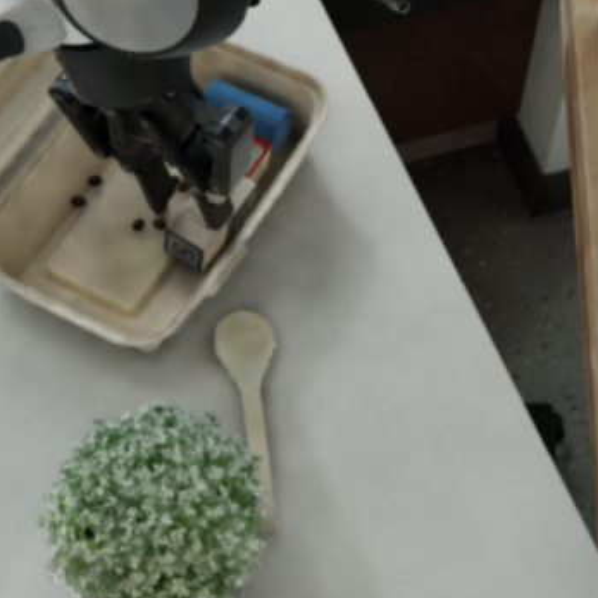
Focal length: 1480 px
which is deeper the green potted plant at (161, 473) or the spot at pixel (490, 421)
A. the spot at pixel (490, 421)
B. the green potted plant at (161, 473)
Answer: A. the spot at pixel (490, 421)
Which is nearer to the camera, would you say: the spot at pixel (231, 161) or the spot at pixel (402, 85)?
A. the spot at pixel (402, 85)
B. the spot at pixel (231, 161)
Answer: B. the spot at pixel (231, 161)
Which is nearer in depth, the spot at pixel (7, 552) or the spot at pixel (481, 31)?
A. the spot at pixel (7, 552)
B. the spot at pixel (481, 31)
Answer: A. the spot at pixel (7, 552)
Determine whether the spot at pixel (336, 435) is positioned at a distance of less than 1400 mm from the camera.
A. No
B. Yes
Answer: B. Yes
